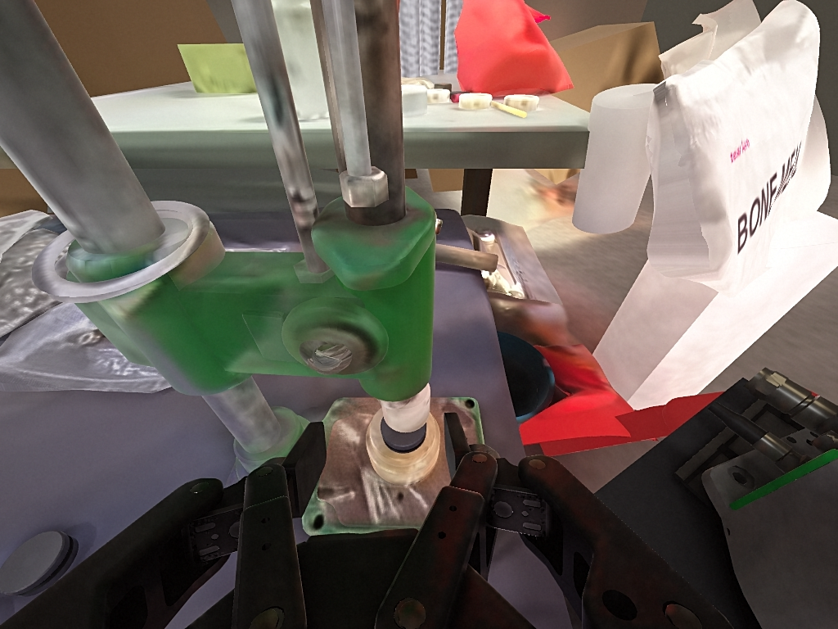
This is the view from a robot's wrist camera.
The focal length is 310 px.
Query: How far in the gripper's pointing direction does the white printed sack at (x=718, y=251) lie beyond the fingertips?
Result: around 19.1 cm
Query: Teleop check — nudging the hand 2 cm forward, would it still be short of the grooved disc at (x=19, y=576)? (yes/no)
Result: yes
Query: Which is closer to the manipulator's fingertips, the spot at (x=434, y=481) or the spot at (x=687, y=206)?
Result: the spot at (x=434, y=481)
Query: what depth is the spot at (x=700, y=205) at
Result: around 33.5 cm
Query: For the gripper to line up with the grooved disc at (x=19, y=576), what vertical move in the end effector's frame is needed?
Result: 11.4 cm down
Query: Work out how much the end effector should move sideways and vertically to point at the white printed sack at (x=718, y=251).
Result: 35.4 cm to the right and 10.4 cm up
Query: My fingers vs the grooved disc at (x=19, y=576): how far apart, left to right?
Result: 24.1 cm to the left
